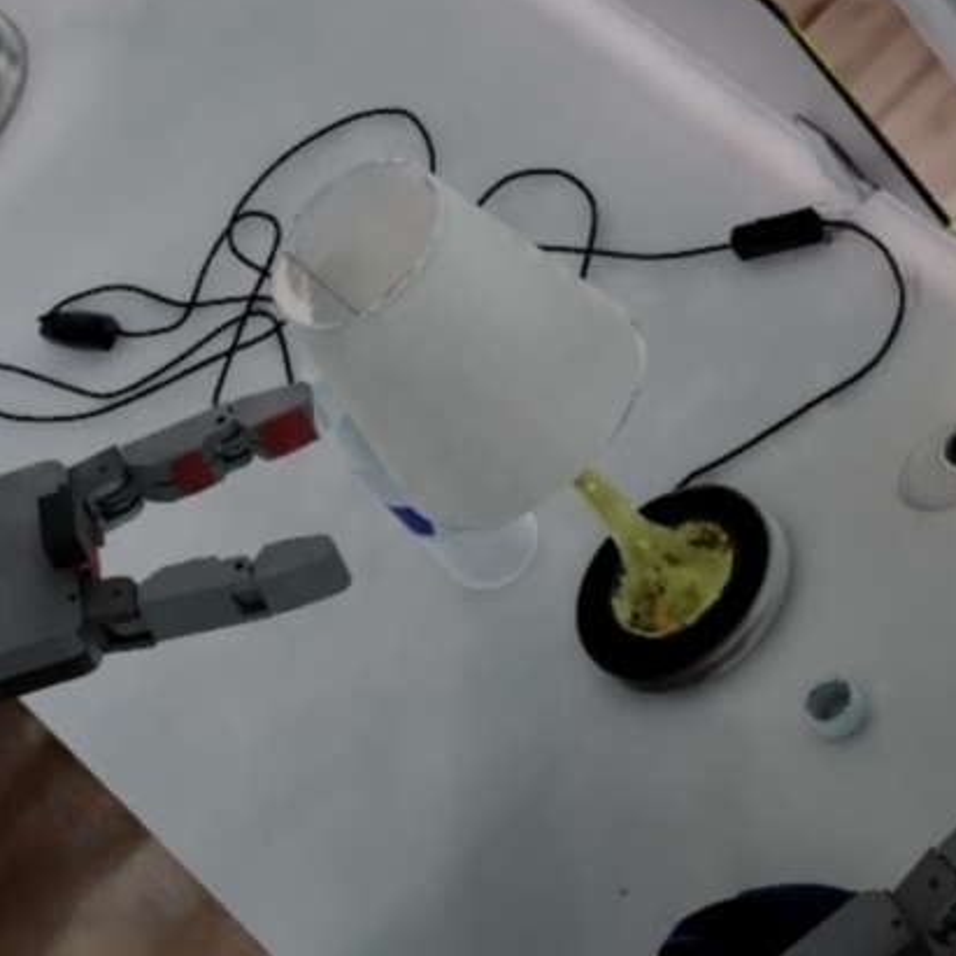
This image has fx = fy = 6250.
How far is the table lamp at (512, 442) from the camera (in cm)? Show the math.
True size ~ 16.1 cm
Edge pixels: (442, 525), (627, 309)
Size in the image = sqrt((627 - 442)**2 + (525 - 309)**2) = 284 px
Distance = focal length * true size / size in the image = 6250 * 16.1 / 284 = 354.3 cm
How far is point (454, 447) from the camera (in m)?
3.469
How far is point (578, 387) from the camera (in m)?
3.479
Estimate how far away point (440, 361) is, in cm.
343.1
